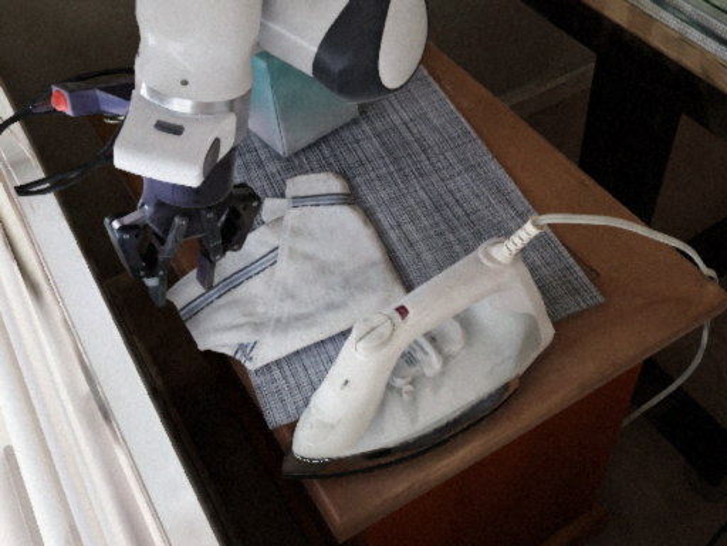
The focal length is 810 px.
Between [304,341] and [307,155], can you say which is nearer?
[304,341]

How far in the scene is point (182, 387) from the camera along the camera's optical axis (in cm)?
145.4

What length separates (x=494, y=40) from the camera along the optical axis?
1664 mm

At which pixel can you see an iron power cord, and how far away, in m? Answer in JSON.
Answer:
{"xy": [567, 218], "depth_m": 0.599}

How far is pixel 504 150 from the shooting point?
893 millimetres

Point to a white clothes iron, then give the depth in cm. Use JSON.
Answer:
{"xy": [469, 330], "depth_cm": 67.3}

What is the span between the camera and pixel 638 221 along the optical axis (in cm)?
81.3

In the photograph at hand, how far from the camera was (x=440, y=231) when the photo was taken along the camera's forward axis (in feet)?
2.70

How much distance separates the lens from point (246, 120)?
24.77 inches

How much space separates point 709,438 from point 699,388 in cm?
18.6

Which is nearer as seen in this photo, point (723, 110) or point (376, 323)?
point (376, 323)

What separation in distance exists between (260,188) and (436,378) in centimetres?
33.5

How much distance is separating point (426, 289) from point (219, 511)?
77.4 centimetres

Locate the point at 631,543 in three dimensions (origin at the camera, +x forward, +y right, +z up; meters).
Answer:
(1.218, 0.403, -0.408)

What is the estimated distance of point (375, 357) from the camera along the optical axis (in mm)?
591

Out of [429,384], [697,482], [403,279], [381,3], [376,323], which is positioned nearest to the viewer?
[381,3]

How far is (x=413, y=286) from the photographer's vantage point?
77.8cm

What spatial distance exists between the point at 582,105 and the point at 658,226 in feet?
1.30

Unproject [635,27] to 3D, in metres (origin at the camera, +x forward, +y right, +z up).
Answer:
(0.895, 0.301, 0.271)
